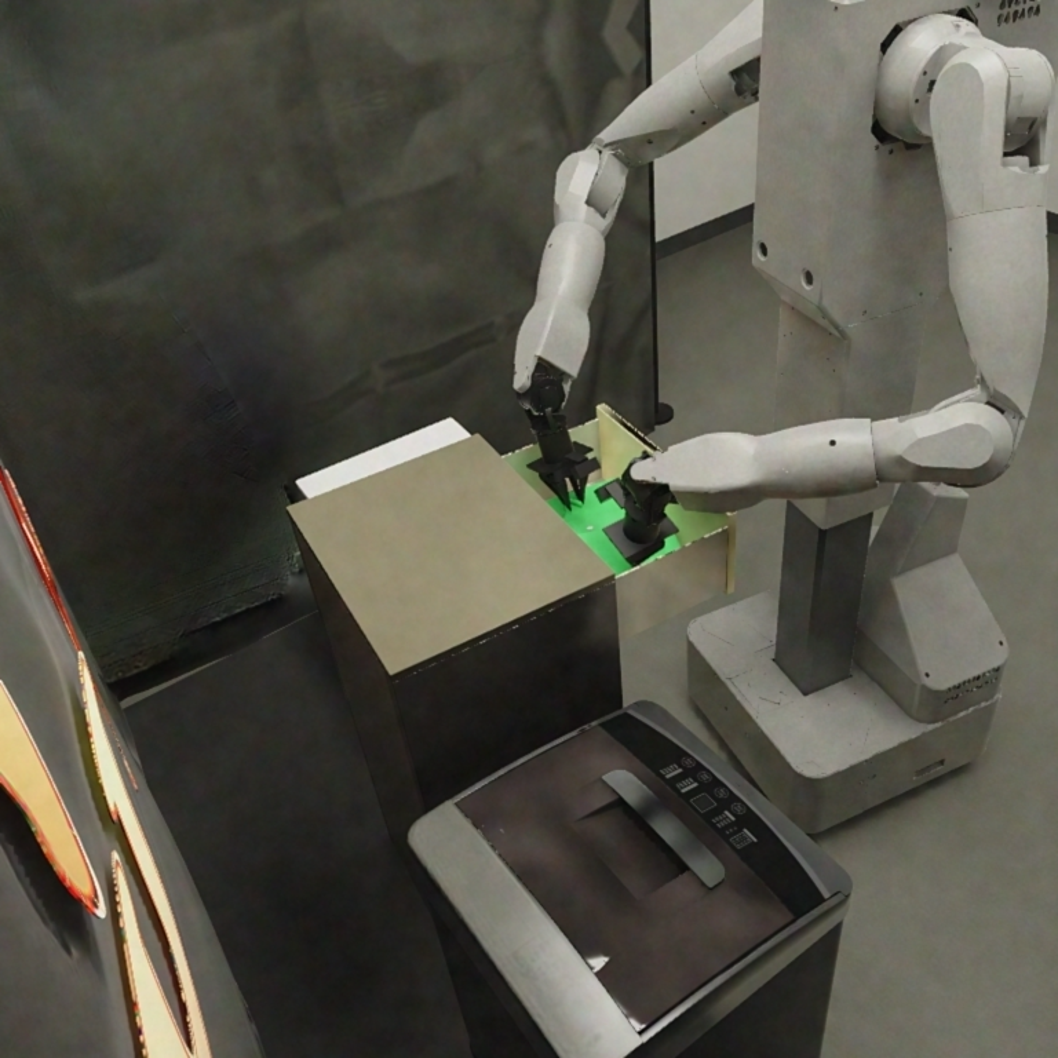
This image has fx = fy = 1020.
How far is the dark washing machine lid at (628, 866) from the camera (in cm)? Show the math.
Physical size: about 40.6 cm
Endpoints: (540, 755), (717, 976)
Size in the image = sqrt((717 - 540)^2 + (976 - 755)^2) = 283 px
Depth = focal length * physical size / size in the image = 1020 * 40.6 / 283 = 146.3 cm
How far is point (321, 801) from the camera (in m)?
2.353
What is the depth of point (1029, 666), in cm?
245.9
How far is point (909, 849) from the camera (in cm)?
211.6
